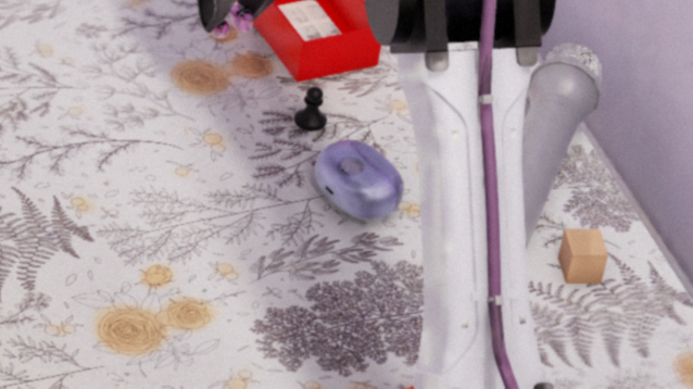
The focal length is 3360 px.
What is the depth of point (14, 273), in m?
2.119
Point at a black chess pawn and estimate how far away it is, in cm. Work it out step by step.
Position in the image: (306, 114)
Opposite edges: (310, 86), (310, 131)
Span in the image = 131 - 86 = 45 px
True span ≈ 3.1 cm
Depth = focal length × true span / span in the image = 3360 × 3.1 / 45 = 231.5 cm
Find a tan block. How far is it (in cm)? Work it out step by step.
Position in the image: (582, 259)
Opposite edges: (582, 229), (582, 283)
Span in the image = 283 - 229 = 54 px
True span ≈ 3.5 cm
Depth = focal length × true span / span in the image = 3360 × 3.5 / 54 = 217.8 cm
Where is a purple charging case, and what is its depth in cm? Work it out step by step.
Position in the image: (372, 198)
Opposite edges: (323, 148), (394, 209)
Span in the image = √((394 - 323)² + (209 - 148)²) = 94 px
True span ≈ 6.3 cm
Depth = focal length × true span / span in the image = 3360 × 6.3 / 94 = 225.2 cm
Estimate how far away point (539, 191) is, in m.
2.202
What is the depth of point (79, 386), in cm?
204.5
